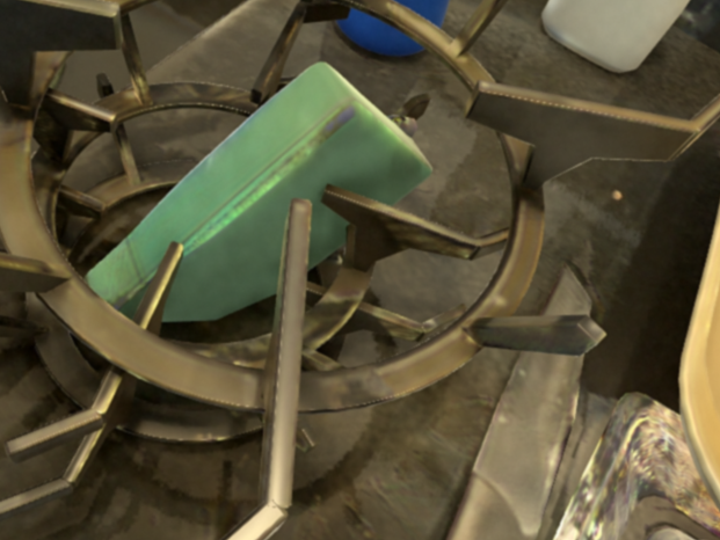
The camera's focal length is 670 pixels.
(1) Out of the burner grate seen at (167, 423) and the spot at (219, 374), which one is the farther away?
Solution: The burner grate seen at (167, 423)
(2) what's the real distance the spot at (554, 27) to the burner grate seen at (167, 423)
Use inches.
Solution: 13.7 inches
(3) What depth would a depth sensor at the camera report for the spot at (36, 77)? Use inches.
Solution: 8.6 inches
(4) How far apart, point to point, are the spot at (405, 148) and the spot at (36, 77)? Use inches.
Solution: 4.9 inches
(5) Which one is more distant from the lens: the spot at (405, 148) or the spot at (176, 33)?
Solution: The spot at (176, 33)
